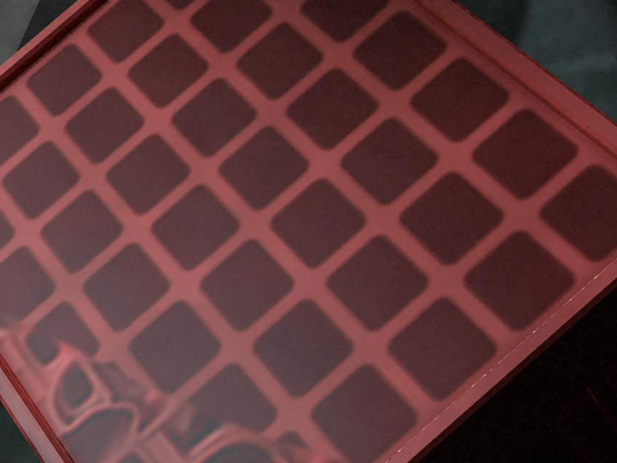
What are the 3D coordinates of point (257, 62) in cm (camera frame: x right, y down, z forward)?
(-2.6, -8.6, 96.1)

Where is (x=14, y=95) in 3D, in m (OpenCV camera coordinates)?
(-0.161, -0.075, 1.036)

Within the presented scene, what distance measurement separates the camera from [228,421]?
829mm

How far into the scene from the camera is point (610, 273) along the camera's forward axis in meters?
0.78

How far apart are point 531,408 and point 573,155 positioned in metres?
0.12

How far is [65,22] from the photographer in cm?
104.5

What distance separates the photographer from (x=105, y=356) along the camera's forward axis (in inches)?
34.90

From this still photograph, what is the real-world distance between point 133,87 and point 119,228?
0.10m

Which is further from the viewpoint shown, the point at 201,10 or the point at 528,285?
the point at 201,10

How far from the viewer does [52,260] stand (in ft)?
3.09

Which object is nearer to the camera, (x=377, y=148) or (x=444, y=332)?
(x=444, y=332)

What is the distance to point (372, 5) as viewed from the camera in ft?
3.11

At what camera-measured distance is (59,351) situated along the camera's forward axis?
90.2 centimetres

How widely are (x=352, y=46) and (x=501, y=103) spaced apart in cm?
10.1

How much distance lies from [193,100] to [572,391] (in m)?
0.28

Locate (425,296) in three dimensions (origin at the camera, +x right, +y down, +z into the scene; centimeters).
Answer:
(5.1, 2.8, 82.1)

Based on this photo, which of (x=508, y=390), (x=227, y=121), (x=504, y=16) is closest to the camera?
(x=508, y=390)

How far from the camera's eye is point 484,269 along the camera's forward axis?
81.5 cm

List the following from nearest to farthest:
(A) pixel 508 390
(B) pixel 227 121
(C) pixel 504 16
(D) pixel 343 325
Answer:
(A) pixel 508 390
(D) pixel 343 325
(B) pixel 227 121
(C) pixel 504 16

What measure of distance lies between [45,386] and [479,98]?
0.800ft

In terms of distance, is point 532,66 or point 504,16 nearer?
point 532,66

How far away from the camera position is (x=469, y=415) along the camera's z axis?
0.77 m

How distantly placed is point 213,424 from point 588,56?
70.6cm
